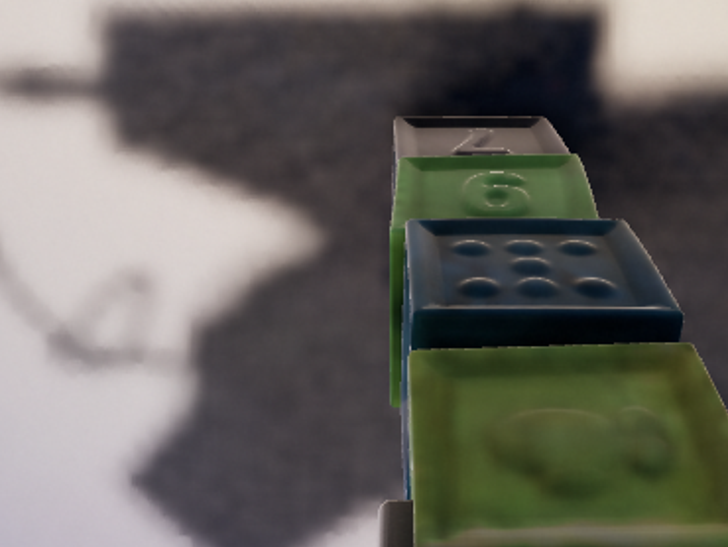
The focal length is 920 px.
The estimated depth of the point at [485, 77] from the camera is thirteen inches.
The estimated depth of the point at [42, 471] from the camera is sixteen inches.
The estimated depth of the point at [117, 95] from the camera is thirteen inches.
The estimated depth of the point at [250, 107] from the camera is thirteen inches.
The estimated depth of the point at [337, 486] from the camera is sixteen inches.
